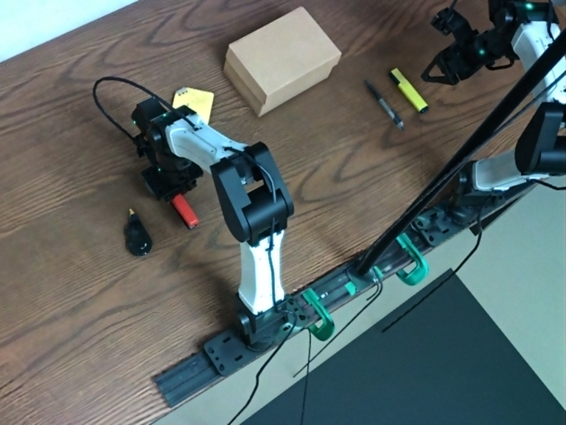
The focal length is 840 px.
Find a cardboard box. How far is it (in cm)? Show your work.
Location: (297, 40)
Opposite edges: (234, 86), (325, 33)
Apparent size = √((325 − 234)² + (86 − 33)²) = 105 px
Actual size ≈ 21.9 cm
Depth = focal length × actual size ÷ apparent size = 840 × 21.9 ÷ 105 = 175.2 cm
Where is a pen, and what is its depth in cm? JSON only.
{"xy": [374, 91], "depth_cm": 184.0}
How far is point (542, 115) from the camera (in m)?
1.30
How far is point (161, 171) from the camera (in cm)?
153.8
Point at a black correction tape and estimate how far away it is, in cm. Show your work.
Location: (137, 231)
Opposite edges: (136, 215), (141, 257)
Apparent size = √((141 − 136)² + (257 − 215)²) = 42 px
Actual size ≈ 8.7 cm
Depth = focal length × actual size ÷ apparent size = 840 × 8.7 ÷ 42 = 174.0 cm
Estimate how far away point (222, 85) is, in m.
1.82
